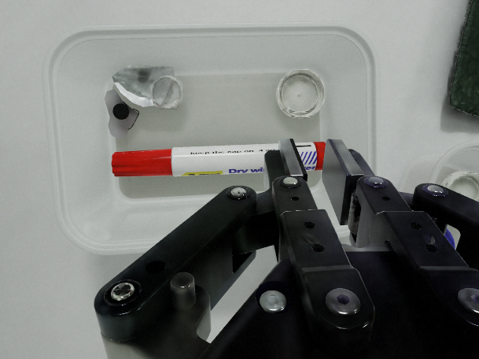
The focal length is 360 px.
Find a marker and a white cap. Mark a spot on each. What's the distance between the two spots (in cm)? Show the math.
Marker: pixel (235, 154), depth ≈ 22.3 cm
White cap: pixel (310, 90), depth ≈ 24.0 cm
Gap across the image ≈ 6.5 cm
Depth gap = 24.0 − 22.3 = 1.7 cm
Straight-line distance = √(gap across the image² + depth gap²) = √(6.5² + 1.7²) = 6.7 cm
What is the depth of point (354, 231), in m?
0.127
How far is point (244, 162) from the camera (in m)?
0.223
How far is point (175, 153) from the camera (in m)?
0.221
